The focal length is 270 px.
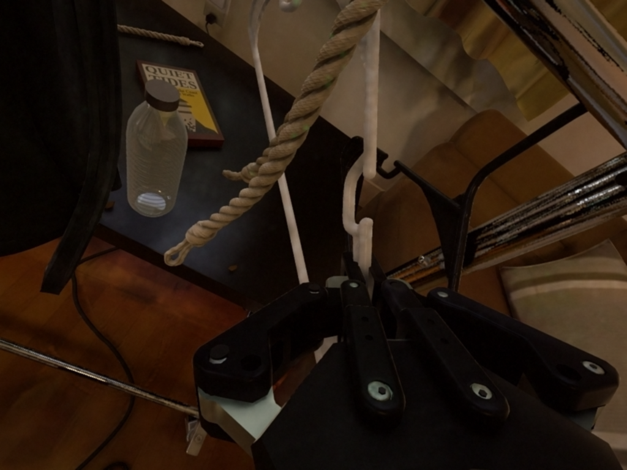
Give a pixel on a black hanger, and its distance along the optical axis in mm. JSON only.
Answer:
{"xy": [457, 208], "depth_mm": 193}

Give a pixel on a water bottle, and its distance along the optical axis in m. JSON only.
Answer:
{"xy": [152, 185], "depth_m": 0.333}

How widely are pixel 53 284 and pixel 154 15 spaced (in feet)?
2.080

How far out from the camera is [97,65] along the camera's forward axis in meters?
0.151

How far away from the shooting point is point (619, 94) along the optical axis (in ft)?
0.365

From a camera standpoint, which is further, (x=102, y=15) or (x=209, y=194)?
(x=209, y=194)

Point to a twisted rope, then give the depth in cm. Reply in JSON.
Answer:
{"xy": [137, 31], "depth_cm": 54.4}

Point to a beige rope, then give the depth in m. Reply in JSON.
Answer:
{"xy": [343, 28], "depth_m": 0.094}

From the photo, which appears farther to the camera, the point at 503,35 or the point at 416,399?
the point at 503,35

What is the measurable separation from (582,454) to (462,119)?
3.938 feet

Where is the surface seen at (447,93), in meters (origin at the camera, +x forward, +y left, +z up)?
(0.984, -0.483, 0.507)

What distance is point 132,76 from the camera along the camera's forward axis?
0.502m

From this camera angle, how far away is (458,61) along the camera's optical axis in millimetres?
882

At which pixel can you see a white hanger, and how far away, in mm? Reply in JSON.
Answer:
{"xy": [371, 44], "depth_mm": 145}

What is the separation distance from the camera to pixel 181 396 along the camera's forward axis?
0.683 meters

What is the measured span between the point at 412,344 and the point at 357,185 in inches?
24.86

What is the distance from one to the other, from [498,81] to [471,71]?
0.096m

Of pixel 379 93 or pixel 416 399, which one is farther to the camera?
pixel 379 93

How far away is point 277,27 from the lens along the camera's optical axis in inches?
37.58

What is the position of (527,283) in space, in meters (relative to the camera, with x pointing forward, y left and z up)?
(0.762, -0.595, -0.134)

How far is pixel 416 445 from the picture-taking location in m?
0.060

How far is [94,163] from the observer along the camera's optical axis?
200mm
